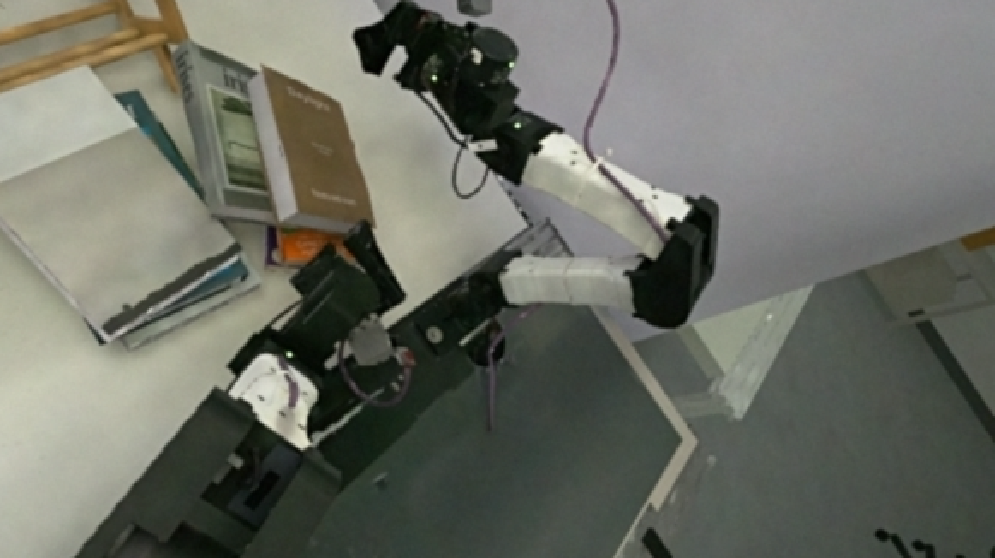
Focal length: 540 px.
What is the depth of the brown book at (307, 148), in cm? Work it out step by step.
Actual size ≈ 21.6 cm
Edge pixels: (290, 77), (328, 232)
Size in the image = √((328 - 290)² + (232 - 77)²) = 160 px
Distance = focal length × actual size / size in the image = 540 × 21.6 / 160 = 72.9 cm
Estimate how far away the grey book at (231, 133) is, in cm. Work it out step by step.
Actual size ≈ 22.3 cm
Edge pixels: (211, 49), (253, 223)
Size in the image = √((253 - 211)² + (223 - 49)²) = 179 px
Distance = focal length × actual size / size in the image = 540 × 22.3 / 179 = 67.3 cm
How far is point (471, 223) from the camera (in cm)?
98.5
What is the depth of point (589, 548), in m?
0.88
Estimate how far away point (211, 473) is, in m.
0.28
